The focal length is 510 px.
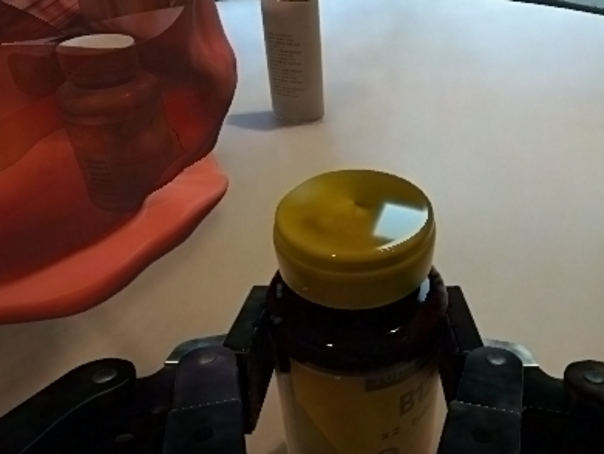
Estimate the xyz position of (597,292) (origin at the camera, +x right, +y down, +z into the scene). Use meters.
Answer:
(0.147, 0.033, 0.238)

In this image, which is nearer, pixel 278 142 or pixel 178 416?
pixel 178 416

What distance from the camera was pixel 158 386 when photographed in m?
0.114

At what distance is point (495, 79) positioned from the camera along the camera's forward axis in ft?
1.559

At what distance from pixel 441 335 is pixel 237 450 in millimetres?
69

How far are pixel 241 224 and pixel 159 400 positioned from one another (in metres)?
0.204

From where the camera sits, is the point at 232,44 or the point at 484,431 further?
the point at 232,44

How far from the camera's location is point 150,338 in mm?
244

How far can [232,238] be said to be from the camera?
0.299m

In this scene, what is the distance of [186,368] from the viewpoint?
0.110 metres

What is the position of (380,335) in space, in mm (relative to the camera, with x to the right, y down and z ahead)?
(19, 26, 121)

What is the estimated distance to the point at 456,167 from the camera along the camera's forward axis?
1.129 feet

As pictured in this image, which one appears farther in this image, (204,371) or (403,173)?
(403,173)

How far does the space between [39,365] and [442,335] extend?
184mm

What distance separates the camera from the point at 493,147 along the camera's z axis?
364mm

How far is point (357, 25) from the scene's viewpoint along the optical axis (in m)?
0.658

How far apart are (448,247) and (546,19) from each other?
0.548m
